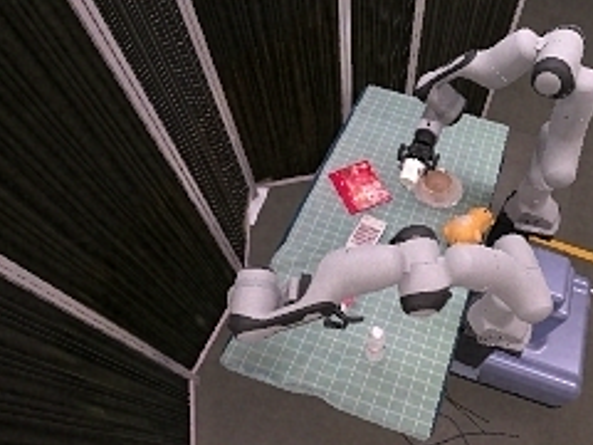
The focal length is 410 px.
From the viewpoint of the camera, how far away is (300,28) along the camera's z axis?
1.817 meters

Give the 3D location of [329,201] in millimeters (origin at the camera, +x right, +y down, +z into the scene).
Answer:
(163, -73, 1628)

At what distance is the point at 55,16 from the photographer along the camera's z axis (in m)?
1.065

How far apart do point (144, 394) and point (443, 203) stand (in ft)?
4.188

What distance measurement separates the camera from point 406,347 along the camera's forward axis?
126.2 cm

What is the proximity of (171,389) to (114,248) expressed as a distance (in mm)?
712

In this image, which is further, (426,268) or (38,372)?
(38,372)

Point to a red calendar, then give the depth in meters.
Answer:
(357, 199), 1.602 meters

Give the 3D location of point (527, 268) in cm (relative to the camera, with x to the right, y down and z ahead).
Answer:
(60.4, 11.7, 93.0)

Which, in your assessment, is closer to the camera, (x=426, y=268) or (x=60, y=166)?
(x=426, y=268)

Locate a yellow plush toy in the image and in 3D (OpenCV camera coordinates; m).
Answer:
(480, 221), at (0.693, -0.005, 1.389)

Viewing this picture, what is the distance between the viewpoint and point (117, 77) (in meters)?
1.230

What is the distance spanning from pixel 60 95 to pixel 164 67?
45.3 centimetres

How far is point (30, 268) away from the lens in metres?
1.170

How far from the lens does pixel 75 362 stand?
125.0 cm

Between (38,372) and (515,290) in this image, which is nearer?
(515,290)

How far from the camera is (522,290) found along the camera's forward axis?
0.882 m

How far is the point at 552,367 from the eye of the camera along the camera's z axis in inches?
56.57

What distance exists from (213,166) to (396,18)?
45.13 inches
